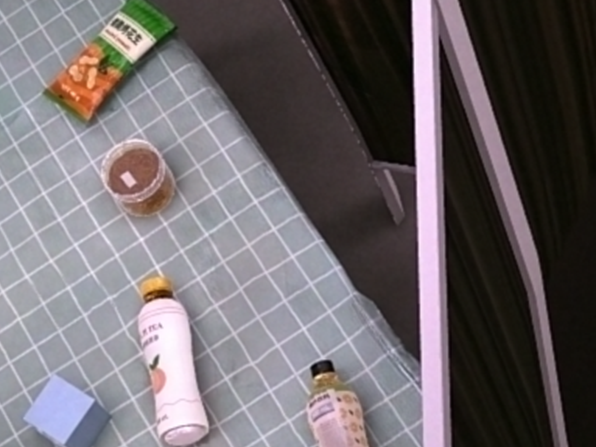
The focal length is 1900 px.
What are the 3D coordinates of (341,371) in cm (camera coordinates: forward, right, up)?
(238.5, 5.5, -18.5)

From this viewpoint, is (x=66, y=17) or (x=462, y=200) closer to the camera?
(x=462, y=200)

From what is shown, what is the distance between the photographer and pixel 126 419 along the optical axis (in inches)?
95.56

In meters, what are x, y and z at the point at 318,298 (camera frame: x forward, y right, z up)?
(2.433, 0.026, -0.095)

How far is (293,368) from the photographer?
7.882ft

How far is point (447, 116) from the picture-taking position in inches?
56.61

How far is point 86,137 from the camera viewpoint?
2.612 m

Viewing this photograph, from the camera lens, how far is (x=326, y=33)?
2.655m

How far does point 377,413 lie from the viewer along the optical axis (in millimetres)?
2350

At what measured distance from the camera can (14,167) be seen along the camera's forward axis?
103.13 inches

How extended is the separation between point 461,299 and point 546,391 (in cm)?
78.4

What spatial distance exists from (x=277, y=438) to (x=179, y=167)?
415 mm

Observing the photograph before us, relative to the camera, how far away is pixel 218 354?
7.989 feet

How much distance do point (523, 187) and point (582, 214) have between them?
364 mm

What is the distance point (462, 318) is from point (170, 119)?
123.1 centimetres

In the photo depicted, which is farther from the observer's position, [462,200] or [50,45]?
[50,45]
